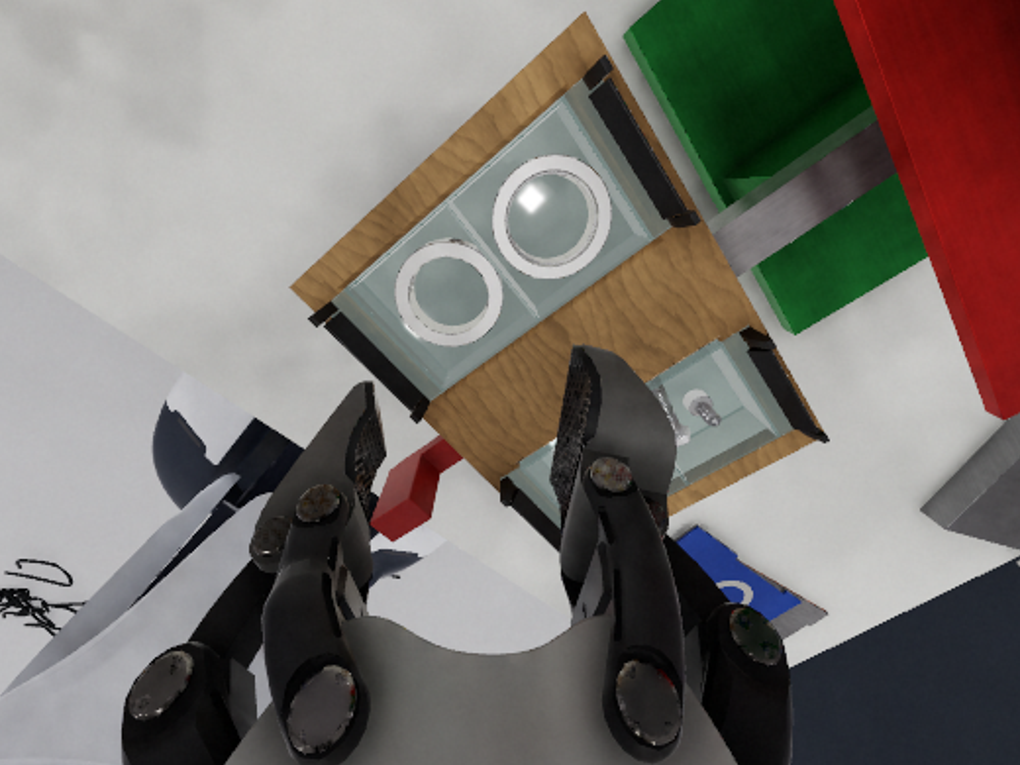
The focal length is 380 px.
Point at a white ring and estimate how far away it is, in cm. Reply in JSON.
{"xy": [461, 252], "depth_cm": 16.1}
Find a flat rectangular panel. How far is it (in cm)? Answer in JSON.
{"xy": [811, 614], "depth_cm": 34.9}
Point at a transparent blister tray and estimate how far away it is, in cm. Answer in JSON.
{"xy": [746, 416], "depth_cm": 20.6}
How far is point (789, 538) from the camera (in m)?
0.318
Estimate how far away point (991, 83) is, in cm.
10.2
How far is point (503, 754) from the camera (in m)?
0.048
